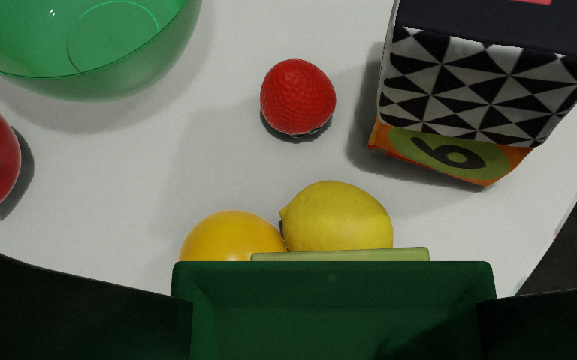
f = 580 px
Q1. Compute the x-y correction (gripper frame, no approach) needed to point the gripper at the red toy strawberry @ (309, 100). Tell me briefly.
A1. Move 0.6 cm to the right and 4.4 cm down.

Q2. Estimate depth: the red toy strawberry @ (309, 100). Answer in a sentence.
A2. The estimated depth of the red toy strawberry @ (309, 100) from the camera is 33.2 cm.

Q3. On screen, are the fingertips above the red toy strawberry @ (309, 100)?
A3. No.

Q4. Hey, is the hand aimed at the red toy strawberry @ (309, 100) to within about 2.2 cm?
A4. no

